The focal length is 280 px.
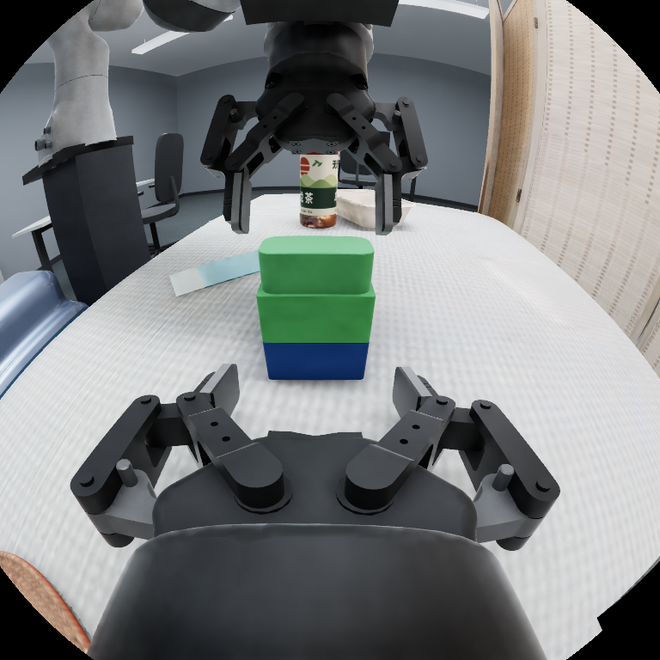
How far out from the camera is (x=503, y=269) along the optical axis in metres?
0.362

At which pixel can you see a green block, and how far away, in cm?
[307, 298], 14.4 cm

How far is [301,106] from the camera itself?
0.139m

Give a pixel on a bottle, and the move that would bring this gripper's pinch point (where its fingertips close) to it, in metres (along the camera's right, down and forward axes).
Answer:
(325, 188), offset (0.000, -0.254, 0.258)

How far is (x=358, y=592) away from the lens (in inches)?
0.71

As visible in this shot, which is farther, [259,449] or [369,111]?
[369,111]

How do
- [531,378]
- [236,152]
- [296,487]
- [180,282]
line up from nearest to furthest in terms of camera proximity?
[296,487], [236,152], [531,378], [180,282]

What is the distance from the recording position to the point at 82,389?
0.508 feet

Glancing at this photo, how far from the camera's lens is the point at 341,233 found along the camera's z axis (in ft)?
1.438

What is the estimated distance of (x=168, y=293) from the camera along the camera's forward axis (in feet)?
0.892

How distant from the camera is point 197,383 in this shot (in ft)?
0.569

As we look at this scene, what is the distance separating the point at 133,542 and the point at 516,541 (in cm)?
15.9

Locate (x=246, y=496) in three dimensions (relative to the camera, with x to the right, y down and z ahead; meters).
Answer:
(-0.019, 0.037, 0.053)

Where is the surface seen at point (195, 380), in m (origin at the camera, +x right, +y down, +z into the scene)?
(-0.093, 0.035, 0.176)

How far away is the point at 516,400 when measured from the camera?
166mm

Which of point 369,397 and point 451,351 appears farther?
point 451,351

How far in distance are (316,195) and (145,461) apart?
0.433 metres

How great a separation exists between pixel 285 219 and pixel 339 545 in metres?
0.545

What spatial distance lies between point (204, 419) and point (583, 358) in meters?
0.319

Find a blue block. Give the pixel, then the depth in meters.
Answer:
(325, 368), 0.175 meters
